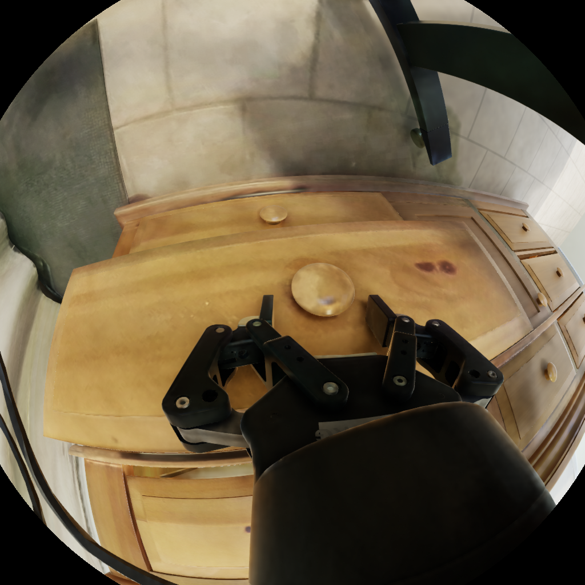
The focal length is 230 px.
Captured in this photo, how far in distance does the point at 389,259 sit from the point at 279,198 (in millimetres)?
296

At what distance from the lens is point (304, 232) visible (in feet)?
0.734

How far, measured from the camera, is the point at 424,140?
41.6 centimetres

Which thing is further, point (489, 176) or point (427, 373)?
point (489, 176)

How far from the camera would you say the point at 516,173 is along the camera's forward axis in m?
0.626

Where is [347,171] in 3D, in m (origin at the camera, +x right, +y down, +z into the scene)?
(0.156, -0.342, 0.589)

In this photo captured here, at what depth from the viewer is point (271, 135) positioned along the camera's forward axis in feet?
1.528

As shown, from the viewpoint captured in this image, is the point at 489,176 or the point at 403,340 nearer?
the point at 403,340

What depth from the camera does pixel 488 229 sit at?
1.740 ft

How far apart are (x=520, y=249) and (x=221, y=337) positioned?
88.7 centimetres

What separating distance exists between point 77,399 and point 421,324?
0.931ft

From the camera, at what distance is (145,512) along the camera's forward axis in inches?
6.09

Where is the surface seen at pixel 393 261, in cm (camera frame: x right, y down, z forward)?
(9.5, -2.9, 20.5)

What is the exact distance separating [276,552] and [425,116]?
0.611 metres

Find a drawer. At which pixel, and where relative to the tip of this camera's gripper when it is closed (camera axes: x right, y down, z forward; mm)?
(523,400), offset (390, 185, 66)

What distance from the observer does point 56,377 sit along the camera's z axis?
11.7 cm

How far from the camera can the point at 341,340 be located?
0.159 m

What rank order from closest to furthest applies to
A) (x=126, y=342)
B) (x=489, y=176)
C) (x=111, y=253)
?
(x=126, y=342)
(x=111, y=253)
(x=489, y=176)
